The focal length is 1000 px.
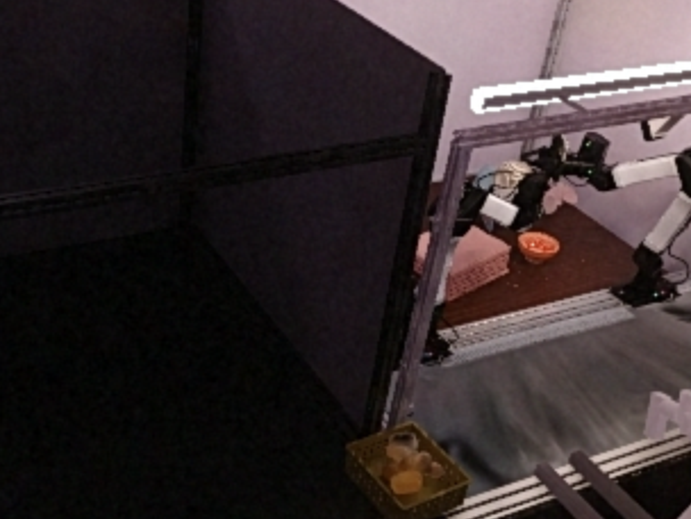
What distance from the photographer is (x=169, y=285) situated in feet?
8.788

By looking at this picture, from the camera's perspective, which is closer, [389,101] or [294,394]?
[389,101]

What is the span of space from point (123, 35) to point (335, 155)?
42.88 inches

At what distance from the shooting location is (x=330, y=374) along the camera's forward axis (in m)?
2.382

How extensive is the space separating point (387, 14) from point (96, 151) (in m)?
0.950

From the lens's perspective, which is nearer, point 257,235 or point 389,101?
point 389,101

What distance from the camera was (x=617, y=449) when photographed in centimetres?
237.2

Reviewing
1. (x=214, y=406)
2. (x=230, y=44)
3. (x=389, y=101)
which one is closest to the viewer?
(x=389, y=101)

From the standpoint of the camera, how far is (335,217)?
87.85 inches

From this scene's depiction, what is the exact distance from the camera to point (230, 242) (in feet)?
9.031

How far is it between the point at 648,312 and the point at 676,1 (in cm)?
89.3

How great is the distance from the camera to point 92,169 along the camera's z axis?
2.741 m

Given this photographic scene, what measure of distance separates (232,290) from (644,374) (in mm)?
1078

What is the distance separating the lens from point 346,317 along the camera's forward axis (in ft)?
7.439

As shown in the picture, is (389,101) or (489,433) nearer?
(389,101)

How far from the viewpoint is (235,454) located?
2.174 m

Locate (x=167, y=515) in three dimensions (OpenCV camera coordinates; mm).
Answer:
(-360, 515, 1996)

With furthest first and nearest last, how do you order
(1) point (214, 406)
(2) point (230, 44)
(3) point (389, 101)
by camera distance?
(2) point (230, 44)
(1) point (214, 406)
(3) point (389, 101)

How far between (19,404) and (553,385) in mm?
1287

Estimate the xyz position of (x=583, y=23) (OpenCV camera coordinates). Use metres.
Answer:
(0.747, -0.747, 3.291)

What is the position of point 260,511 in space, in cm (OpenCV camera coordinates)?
(-17.5, 51.4, 204.6)

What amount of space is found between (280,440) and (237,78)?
0.921 meters

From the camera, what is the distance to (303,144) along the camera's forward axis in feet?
7.537
